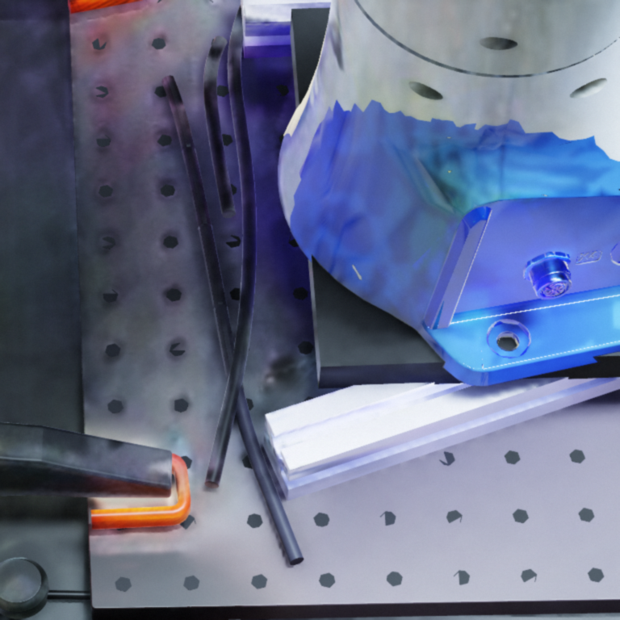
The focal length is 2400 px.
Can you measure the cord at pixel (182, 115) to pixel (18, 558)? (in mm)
about 208 mm

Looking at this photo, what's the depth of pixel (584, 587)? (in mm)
about 903 mm

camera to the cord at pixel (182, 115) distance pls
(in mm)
about 1001 mm

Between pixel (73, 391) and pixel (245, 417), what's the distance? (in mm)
about 74 mm

